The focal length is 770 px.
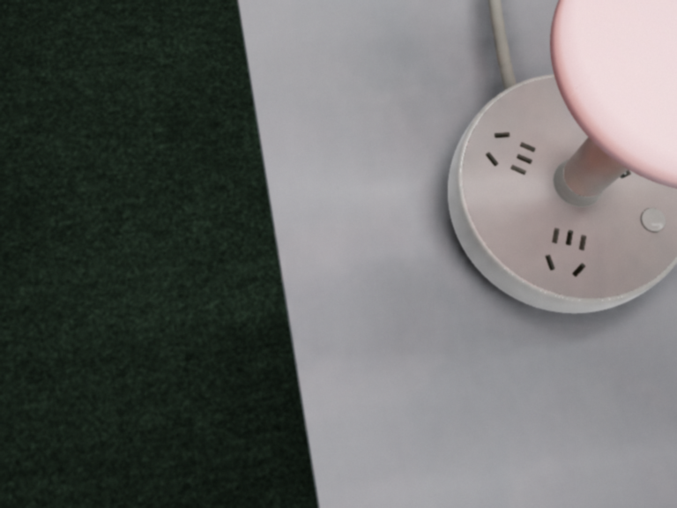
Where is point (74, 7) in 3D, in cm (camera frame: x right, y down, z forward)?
(-37.3, -34.8, 108.7)

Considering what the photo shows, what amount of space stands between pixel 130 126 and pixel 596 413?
2.731 ft

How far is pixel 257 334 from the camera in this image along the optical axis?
980 millimetres

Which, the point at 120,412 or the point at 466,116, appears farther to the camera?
the point at 120,412

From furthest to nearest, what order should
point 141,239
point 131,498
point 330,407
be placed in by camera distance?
point 141,239 → point 131,498 → point 330,407

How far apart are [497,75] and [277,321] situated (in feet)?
2.073

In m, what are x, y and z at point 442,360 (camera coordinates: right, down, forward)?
(0.049, 0.050, 0.361)

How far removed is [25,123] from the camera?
103.6 cm

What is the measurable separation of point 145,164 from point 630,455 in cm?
81.1

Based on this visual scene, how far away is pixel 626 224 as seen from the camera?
35.5 cm

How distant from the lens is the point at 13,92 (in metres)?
1.046

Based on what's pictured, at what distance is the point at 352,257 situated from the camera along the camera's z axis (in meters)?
0.371

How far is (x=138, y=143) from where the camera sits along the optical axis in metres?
1.039

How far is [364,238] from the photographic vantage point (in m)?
0.374

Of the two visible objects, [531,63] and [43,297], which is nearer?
[531,63]

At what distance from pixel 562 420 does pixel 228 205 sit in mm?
726

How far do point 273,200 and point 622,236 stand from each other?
16.5 cm

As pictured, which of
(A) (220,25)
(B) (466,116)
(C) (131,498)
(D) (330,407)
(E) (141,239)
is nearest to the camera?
(D) (330,407)

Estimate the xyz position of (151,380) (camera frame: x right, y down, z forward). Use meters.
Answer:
(-0.233, 0.157, 0.956)

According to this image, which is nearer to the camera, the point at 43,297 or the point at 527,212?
the point at 527,212

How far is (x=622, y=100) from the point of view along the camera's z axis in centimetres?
22.3

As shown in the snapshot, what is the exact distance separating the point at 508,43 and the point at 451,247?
118 mm

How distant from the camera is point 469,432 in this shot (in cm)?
35.3
